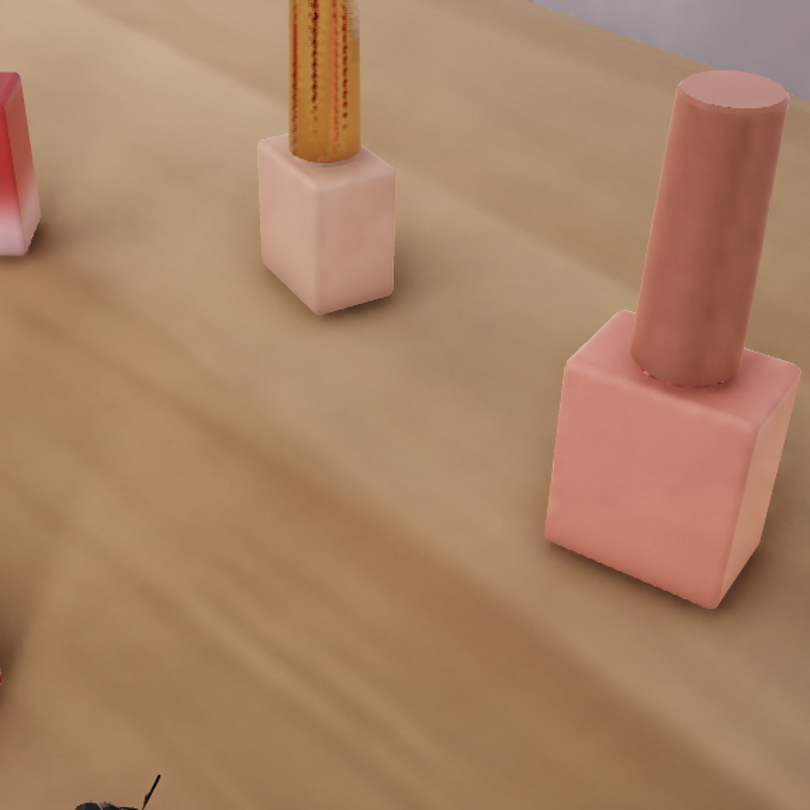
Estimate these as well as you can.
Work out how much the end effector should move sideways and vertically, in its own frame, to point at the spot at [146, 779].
left 2 inches / down 2 inches
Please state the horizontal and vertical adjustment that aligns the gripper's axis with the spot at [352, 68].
1 inch left and 1 inch up
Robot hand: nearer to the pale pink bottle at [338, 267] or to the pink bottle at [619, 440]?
the pink bottle
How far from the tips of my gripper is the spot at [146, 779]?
about 4 inches
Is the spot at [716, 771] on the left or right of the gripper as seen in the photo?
right
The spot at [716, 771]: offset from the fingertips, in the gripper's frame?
right 2 inches / down 2 inches / forward 3 inches
